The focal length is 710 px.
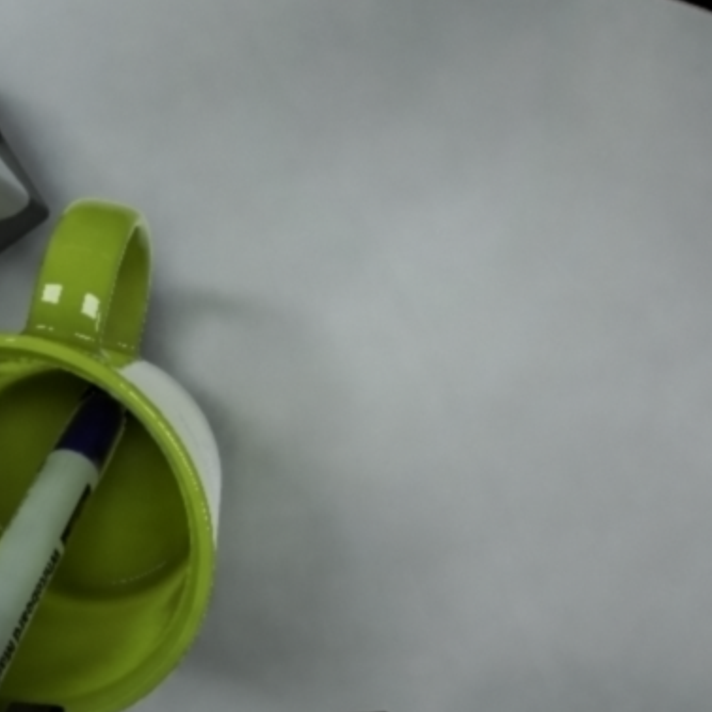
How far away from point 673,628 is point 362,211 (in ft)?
0.666

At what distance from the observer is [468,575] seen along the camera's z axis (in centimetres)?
23.8

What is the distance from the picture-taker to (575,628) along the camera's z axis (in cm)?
24.5

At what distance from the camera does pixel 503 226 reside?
0.241m

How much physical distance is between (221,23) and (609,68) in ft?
0.494

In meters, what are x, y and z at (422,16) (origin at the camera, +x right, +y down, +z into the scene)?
(0.028, -0.123, 0.238)

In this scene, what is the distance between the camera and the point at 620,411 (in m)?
0.248

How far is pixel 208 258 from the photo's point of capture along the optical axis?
22.4 cm

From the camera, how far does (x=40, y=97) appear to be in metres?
0.215

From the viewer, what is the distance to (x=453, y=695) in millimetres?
237

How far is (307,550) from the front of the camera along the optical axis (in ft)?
0.751

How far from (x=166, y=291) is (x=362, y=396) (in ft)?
0.238

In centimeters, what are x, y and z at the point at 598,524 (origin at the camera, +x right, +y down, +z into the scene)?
(9.0, 6.2, 24.6)

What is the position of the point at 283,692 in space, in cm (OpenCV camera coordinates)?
(-2.1, 11.7, 22.7)

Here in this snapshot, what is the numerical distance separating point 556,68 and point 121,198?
168 mm

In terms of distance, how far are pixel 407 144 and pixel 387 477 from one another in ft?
0.370

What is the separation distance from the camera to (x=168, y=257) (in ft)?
0.729

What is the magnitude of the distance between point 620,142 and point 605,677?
20.3 cm
